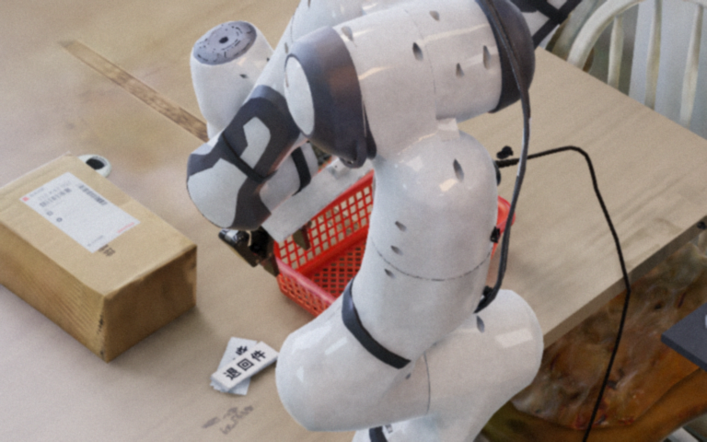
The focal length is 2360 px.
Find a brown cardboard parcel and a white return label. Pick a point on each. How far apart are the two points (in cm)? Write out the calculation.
Brown cardboard parcel: at (125, 284), depth ≈ 265.1 cm
White return label: at (255, 357), depth ≈ 269.5 cm
Difference across the image ≈ 16.7 cm
Depth difference = 269.5 − 265.1 = 4.4 cm
Distance = √(difference across the image² + depth difference²) = √(16.7² + 4.4²) = 17.3 cm
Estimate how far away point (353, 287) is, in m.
2.13
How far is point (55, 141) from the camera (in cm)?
300.8
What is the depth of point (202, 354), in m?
2.71
